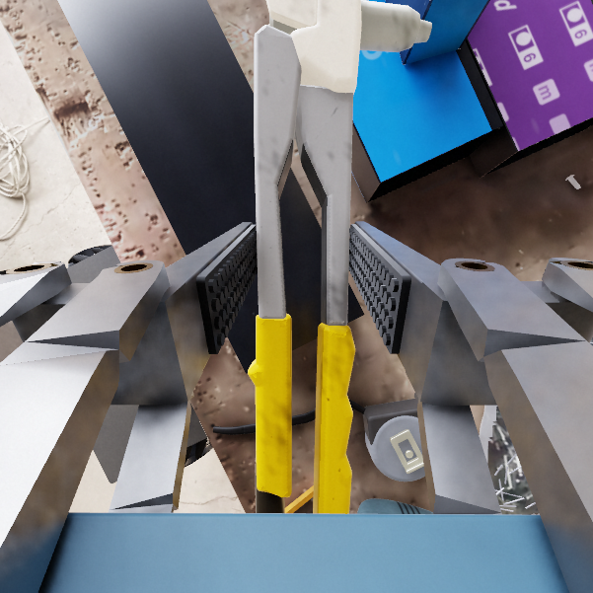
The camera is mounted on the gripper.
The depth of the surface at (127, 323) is 0.031 m.
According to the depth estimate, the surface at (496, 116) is 0.197 m from the camera.
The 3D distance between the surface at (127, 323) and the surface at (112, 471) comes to 0.939 m.
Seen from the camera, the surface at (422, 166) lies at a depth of 0.239 m.
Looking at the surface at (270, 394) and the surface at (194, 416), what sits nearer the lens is the surface at (270, 394).
